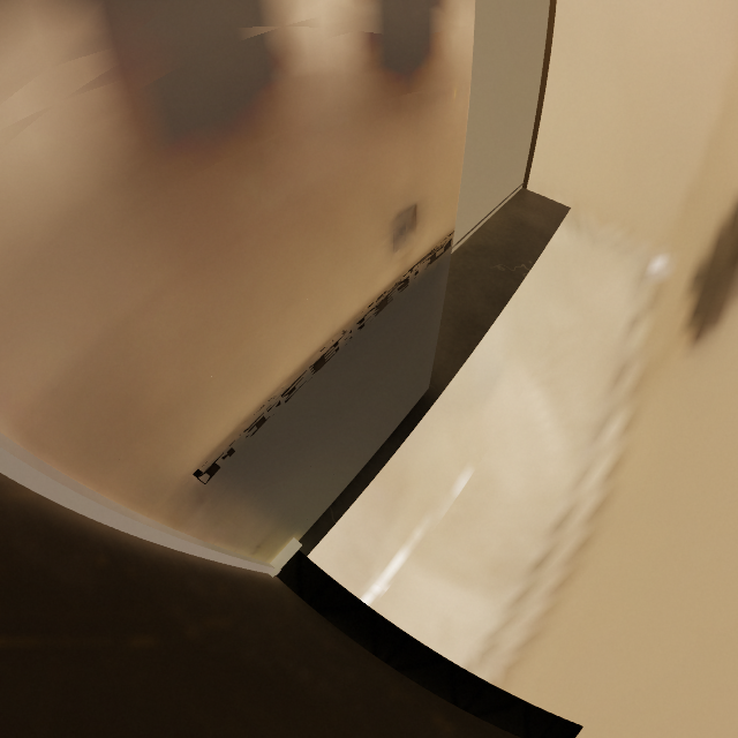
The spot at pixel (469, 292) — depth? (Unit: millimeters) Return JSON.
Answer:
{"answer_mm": 2223}
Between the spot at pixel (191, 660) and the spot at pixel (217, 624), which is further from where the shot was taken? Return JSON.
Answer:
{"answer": "spot at pixel (217, 624)"}
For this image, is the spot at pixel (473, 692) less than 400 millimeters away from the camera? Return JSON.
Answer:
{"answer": false}
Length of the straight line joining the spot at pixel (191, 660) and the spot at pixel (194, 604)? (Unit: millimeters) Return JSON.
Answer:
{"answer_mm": 185}
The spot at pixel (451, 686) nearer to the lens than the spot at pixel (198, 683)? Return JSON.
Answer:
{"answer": false}
